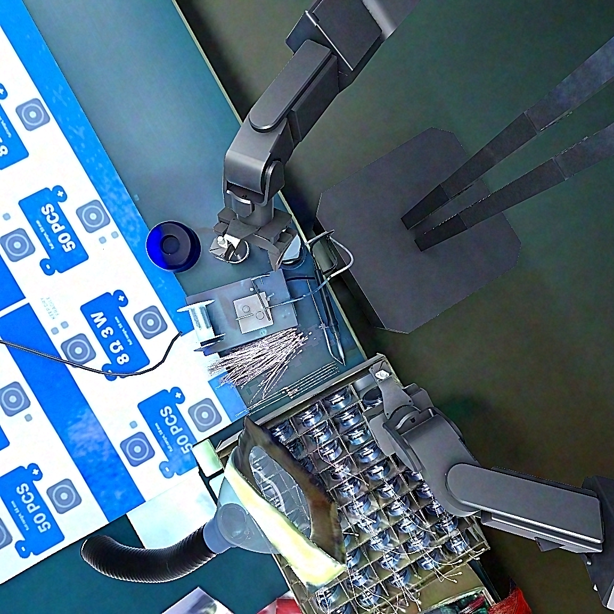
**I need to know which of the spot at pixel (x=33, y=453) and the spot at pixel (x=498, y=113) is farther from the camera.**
It would be the spot at pixel (x=498, y=113).

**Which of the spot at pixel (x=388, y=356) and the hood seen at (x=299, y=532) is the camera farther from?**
the spot at pixel (x=388, y=356)

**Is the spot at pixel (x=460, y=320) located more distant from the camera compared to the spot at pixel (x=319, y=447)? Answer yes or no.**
yes

